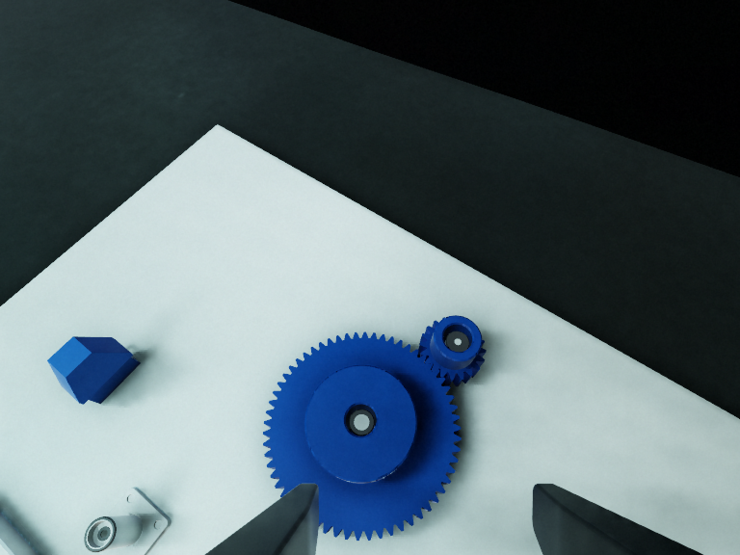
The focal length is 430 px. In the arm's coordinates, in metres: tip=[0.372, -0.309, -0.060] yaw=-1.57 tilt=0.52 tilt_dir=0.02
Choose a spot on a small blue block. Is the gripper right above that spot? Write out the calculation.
Small blue block: at (81, 368)
Spot straight below the gripper: (413, 506)
Error right in the picture ≈ -0.100 m
Error up in the picture ≈ 0.037 m
Picture right, in the arm's axes = (cos(yaw), sin(yaw)) = (cos(-1.57), sin(-1.57)) = (0.001, -1.000)
Picture up, in the arm's axes = (-sin(yaw), cos(yaw)) = (1.000, 0.001)
Move = error right × picture right + error up × picture up = -0.100 × (0.001, -1.000) + 0.037 × (1.000, 0.001) = (0.037, 0.100) m
New position = tip + move = (0.372, -0.309) + (0.037, 0.100) = (0.409, -0.209) m
Length of the move = √(0.037² + 0.100²) = 0.107 m
Lined up (within 0.02 m)? 0.107 ≥ 0.02, so no
